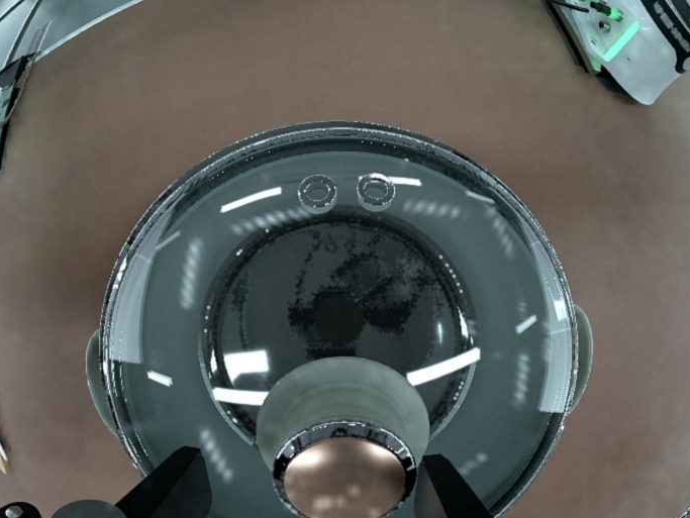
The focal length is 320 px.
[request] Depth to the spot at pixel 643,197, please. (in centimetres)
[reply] It's roughly 28.0 centimetres from the lens.
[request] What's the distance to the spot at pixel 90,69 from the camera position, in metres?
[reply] The spot at pixel 90,69 sits about 0.271 metres away.
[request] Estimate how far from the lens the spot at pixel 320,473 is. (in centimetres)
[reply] 6.8 centimetres or so.
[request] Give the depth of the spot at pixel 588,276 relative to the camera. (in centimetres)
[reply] The spot at pixel 588,276 sits about 27.3 centimetres away.
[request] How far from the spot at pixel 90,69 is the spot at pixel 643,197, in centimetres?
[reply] ~76.1 centimetres
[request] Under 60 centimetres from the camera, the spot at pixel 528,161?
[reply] Yes
